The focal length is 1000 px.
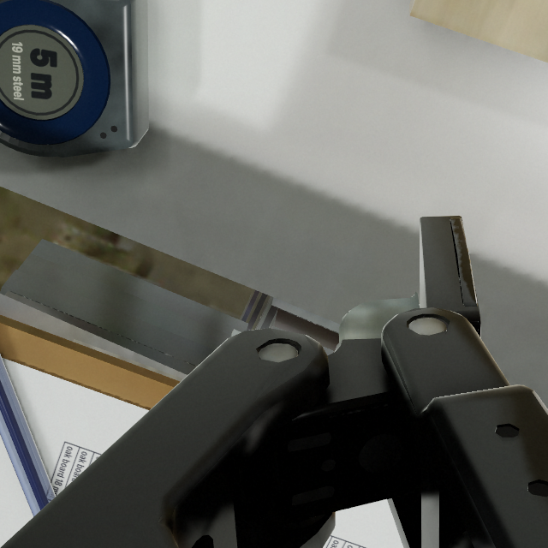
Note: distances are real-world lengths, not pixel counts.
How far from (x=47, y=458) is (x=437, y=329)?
0.649ft

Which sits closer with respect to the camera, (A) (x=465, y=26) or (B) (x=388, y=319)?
(B) (x=388, y=319)

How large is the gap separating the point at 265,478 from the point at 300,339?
1.7cm

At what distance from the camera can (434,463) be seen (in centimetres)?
10.2

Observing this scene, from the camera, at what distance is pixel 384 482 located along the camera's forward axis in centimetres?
12.4

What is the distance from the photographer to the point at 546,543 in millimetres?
81

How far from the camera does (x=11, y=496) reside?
0.303 metres

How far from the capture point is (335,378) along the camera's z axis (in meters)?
0.124

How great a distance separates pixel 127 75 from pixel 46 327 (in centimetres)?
9.5

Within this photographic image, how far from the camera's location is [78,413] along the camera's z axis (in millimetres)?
287

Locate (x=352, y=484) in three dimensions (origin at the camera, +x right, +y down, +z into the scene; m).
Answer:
(0.010, 0.026, 0.123)

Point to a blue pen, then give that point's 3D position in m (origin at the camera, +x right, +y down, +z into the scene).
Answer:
(17, 428), at (-0.071, 0.043, 0.284)

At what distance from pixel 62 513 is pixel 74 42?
0.958ft

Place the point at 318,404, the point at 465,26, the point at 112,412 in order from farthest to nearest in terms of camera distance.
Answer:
the point at 465,26
the point at 112,412
the point at 318,404

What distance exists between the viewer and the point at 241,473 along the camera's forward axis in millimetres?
125

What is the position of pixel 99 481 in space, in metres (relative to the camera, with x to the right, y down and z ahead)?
(-0.017, 0.020, 0.099)

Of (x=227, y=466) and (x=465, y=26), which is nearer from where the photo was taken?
(x=227, y=466)

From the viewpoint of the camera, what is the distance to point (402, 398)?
0.376 ft
